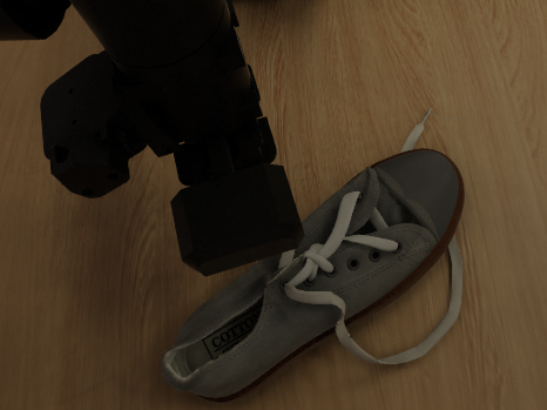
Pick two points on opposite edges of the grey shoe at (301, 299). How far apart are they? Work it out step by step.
True size ~ 23.8 cm
Edges: (191, 392), (457, 169)
Size in pixels = sqrt((457 - 191)**2 + (392 - 169)**2) = 347 px
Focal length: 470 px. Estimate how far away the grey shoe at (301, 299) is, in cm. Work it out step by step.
Depth = focal length * true size / size in pixels = 470 * 23.8 / 347 = 32.2 cm
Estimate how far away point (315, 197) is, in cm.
39.1
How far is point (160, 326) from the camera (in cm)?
36.7
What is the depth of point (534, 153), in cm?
38.3
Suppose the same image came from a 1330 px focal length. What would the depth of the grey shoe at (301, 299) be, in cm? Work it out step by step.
Depth = focal length * true size / size in pixels = 1330 * 23.8 / 347 = 91.2 cm
